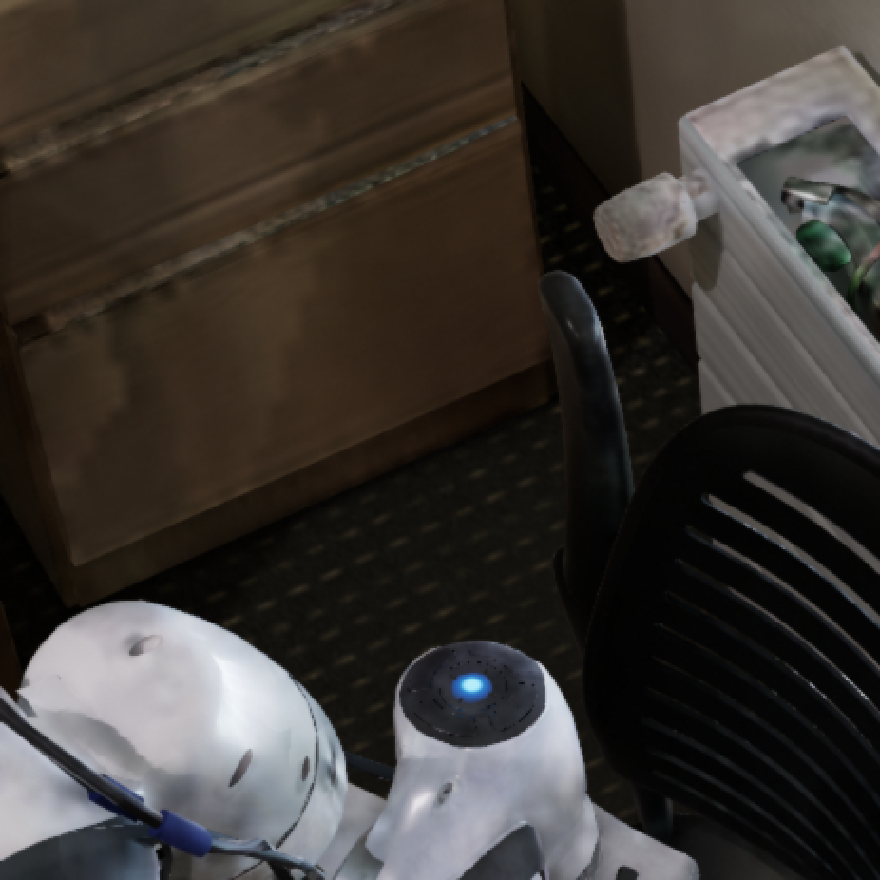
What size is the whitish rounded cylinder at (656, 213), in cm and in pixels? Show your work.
Physical size ≈ 7.7 cm
Edge pixels: (601, 239), (714, 187)
Size in the image = sqrt((714 - 601)^2 + (239 - 187)^2) = 124 px
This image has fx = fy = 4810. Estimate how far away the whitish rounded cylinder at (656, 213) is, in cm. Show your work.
Distance from the camera = focal length * physical size / size in the image = 4810 * 7.7 / 124 = 298.7 cm
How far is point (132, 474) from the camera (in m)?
3.409
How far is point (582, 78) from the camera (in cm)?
357.2
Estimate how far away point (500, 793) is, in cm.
225.7
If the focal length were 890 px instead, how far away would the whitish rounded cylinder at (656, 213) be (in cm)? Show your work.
Distance from the camera = focal length * physical size / size in the image = 890 * 7.7 / 124 = 55.3 cm
